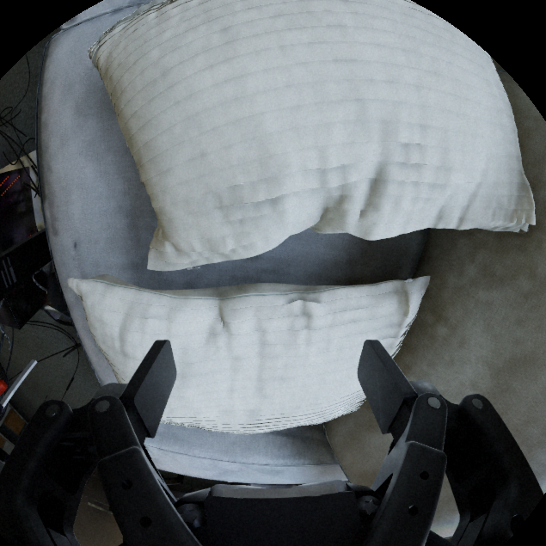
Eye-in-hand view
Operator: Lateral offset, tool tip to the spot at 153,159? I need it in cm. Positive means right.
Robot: -7.5
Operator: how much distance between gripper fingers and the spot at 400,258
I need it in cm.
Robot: 29.4
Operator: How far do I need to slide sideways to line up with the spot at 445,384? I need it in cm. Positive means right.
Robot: 25.9
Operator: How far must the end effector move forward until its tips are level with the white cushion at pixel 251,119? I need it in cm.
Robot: 3.4
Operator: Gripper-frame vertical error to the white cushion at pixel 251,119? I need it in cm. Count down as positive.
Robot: -11.3
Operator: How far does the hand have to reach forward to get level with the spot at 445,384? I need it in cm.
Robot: 8.3
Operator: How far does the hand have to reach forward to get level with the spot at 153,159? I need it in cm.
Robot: 6.2
